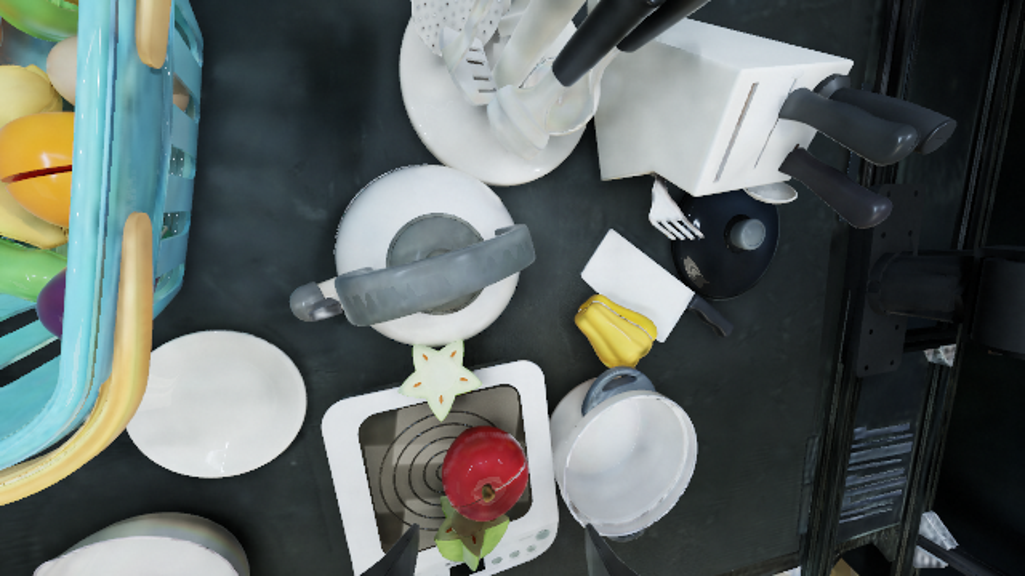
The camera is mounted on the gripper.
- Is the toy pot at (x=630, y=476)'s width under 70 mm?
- nope
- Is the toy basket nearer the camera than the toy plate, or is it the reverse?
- the toy basket
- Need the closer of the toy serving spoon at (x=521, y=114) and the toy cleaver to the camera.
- the toy serving spoon
